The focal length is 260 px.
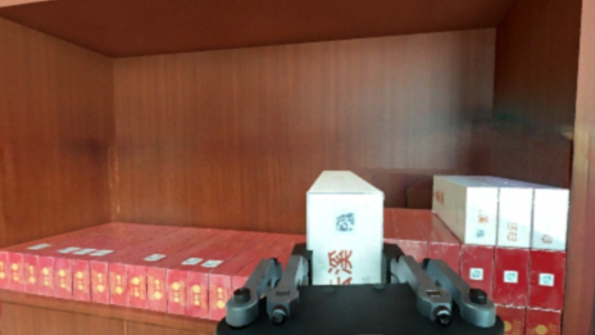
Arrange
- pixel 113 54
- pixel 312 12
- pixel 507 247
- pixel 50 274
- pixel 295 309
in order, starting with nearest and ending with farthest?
pixel 295 309 → pixel 507 247 → pixel 312 12 → pixel 50 274 → pixel 113 54

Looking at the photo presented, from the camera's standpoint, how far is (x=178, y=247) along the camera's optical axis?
70.0 cm

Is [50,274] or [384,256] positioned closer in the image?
[384,256]

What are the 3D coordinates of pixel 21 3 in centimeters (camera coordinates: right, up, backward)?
(-59.4, 36.0, -68.1)

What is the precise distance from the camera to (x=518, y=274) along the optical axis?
13.82 inches

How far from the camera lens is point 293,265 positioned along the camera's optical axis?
0.114 m

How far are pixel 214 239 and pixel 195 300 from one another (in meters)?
0.222

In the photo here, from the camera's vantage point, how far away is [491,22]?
1.921ft

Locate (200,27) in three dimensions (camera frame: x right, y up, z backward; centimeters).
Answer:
(-23.7, 35.9, -72.8)

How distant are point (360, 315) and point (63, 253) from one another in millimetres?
828

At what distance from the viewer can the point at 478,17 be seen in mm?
569

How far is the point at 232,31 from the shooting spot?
0.737 m

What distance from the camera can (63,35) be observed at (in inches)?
32.93

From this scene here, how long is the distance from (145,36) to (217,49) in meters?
0.183

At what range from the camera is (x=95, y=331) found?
2.095 feet

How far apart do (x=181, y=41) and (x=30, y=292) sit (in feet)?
2.361

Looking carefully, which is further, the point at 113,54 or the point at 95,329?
the point at 113,54
